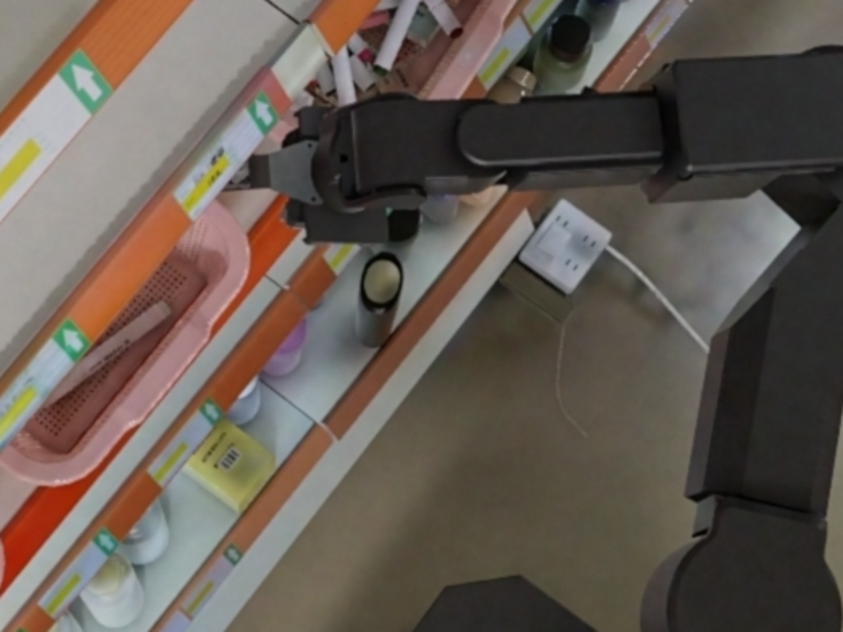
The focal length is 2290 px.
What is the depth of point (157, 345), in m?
1.864
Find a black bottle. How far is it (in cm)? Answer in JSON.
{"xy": [384, 270], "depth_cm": 262.9}
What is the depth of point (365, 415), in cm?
283.6
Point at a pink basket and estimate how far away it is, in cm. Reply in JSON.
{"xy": [224, 276], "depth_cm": 180.9}
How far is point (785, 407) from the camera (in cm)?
158.8
